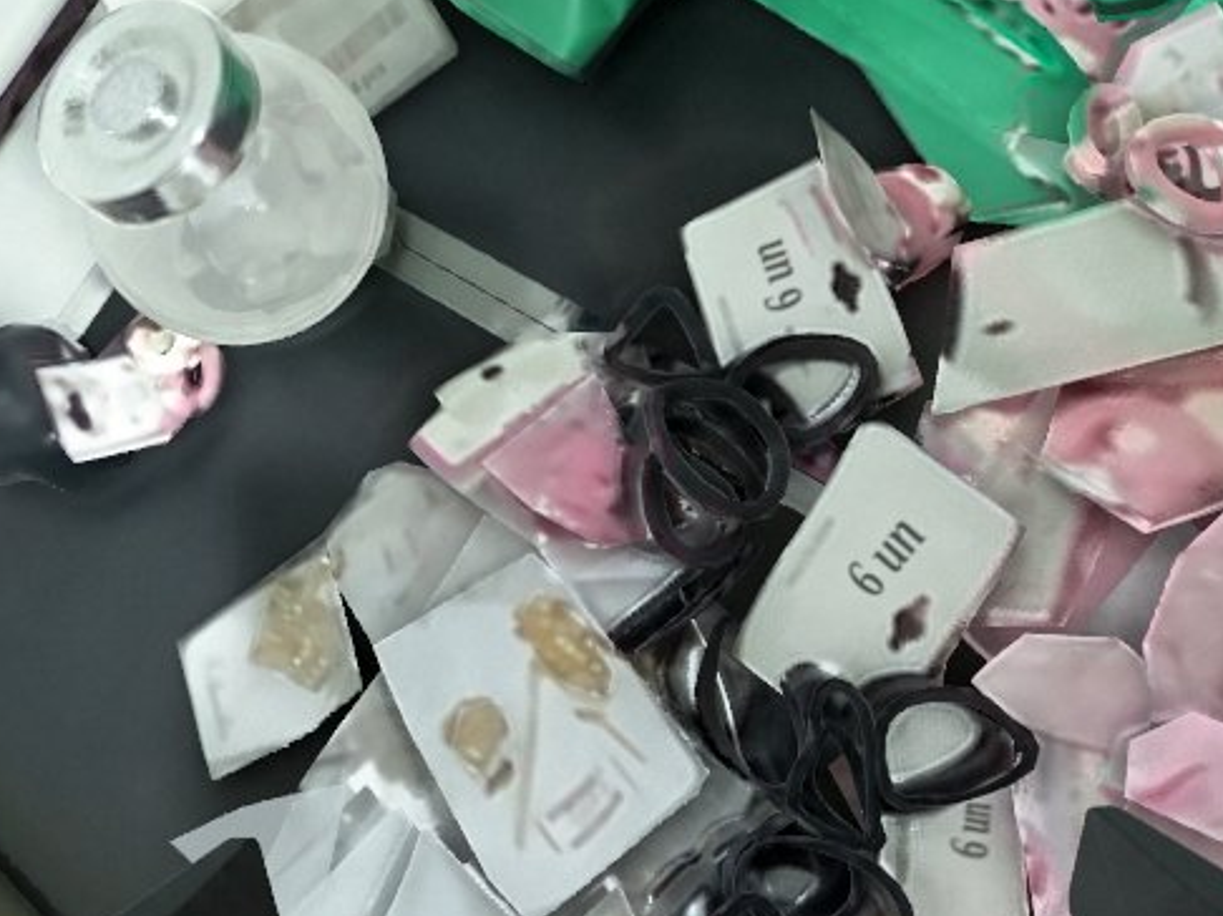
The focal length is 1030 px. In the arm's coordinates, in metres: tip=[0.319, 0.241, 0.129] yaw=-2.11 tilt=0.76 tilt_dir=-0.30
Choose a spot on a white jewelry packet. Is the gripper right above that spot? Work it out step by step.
White jewelry packet: pixel (554, 804)
Spot straight below the gripper: (792, 835)
Error right in the picture: about -0.055 m
Error up in the picture: about 0.008 m
Picture right, in the arm's axes = (cos(yaw), sin(yaw)) = (cos(-2.11), sin(-2.11)) = (-0.513, -0.858)
Picture up, in the arm's axes = (-sin(yaw), cos(yaw)) = (0.858, -0.513)
Move = error right * picture right + error up * picture up = -0.055 * (-0.513, -0.858) + 0.008 * (0.858, -0.513) = (0.035, 0.043) m
Target = tip + move = (0.319, 0.241) + (0.035, 0.043) = (0.354, 0.284) m
Distance to move = sqrt(0.035^2 + 0.043^2) = 0.055 m
Lined up (within 0.02 m)? 0.055 >= 0.02, so no
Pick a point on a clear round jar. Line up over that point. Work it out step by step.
Clear round jar: pixel (333, 184)
Spot straight below the gripper: (792, 835)
Error right in the picture: about -0.117 m
Error up in the picture: about 0.178 m
Picture right, in the arm's axes = (cos(yaw), sin(yaw)) = (cos(-2.11), sin(-2.11)) = (-0.513, -0.858)
Picture up, in the arm's axes = (-sin(yaw), cos(yaw)) = (0.858, -0.513)
Move = error right * picture right + error up * picture up = -0.117 * (-0.513, -0.858) + 0.178 * (0.858, -0.513) = (0.213, 0.009) m
Target = tip + move = (0.319, 0.241) + (0.213, 0.009) = (0.532, 0.250) m
Distance to move = sqrt(0.213^2 + 0.009^2) = 0.213 m
Lined up before moving (within 0.02 m)? 0.213 >= 0.02, so no
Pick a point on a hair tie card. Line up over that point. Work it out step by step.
Hair tie card: pixel (892, 587)
Spot straight below the gripper: (792, 835)
Error right in the picture: about 0.026 m
Error up in the picture: about 0.054 m
Picture right, in the arm's axes = (cos(yaw), sin(yaw)) = (cos(-2.11), sin(-2.11)) = (-0.513, -0.858)
Picture up, in the arm's axes = (-sin(yaw), cos(yaw)) = (0.858, -0.513)
Move = error right * picture right + error up * picture up = 0.026 * (-0.513, -0.858) + 0.054 * (0.858, -0.513) = (0.033, -0.050) m
Target = tip + move = (0.319, 0.241) + (0.033, -0.050) = (0.352, 0.191) m
Distance to move = sqrt(0.033^2 + (-0.050)^2) = 0.060 m
Lined up before moving (within 0.02 m)? 0.060 >= 0.02, so no
